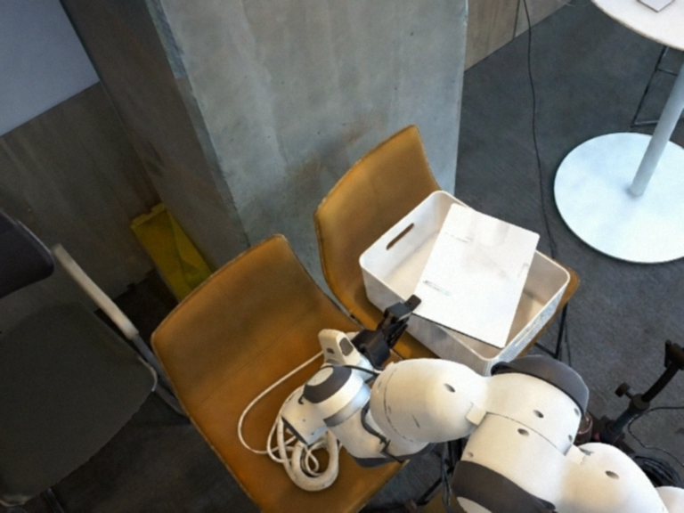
What's the actual width of the white lid at <482, 305> (meters)? Tell me briefly.
Answer:
Probably around 0.20 metres.
What's the distance to the white lid at <482, 305> from the camera position (meters)? Tell me briefly.
Answer:
Around 1.39 metres.
